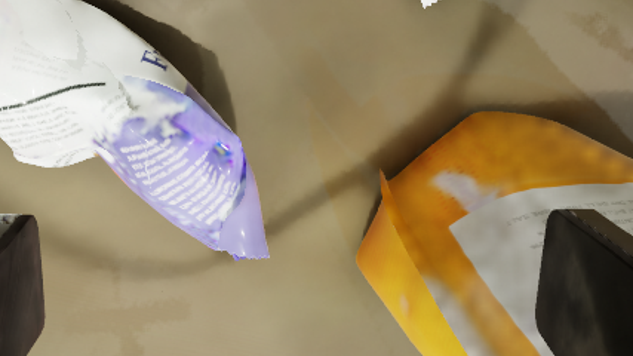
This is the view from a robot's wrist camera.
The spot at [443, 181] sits 10.6 inches from the camera.
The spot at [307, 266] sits 12.0 inches from the camera.
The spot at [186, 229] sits 8.6 inches from the camera.
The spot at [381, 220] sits 11.4 inches from the camera.
